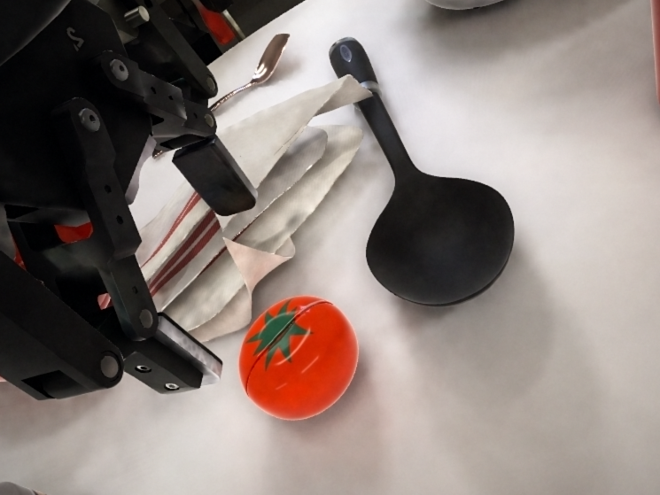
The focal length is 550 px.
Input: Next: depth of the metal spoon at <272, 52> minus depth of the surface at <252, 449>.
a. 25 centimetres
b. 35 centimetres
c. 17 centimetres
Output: a.
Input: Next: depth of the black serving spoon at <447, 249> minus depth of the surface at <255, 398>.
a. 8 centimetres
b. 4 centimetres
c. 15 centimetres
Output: b.
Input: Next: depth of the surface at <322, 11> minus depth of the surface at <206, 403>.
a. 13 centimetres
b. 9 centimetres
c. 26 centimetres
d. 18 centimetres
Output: c.
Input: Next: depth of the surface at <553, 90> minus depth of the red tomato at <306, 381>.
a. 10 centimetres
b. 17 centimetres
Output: a.
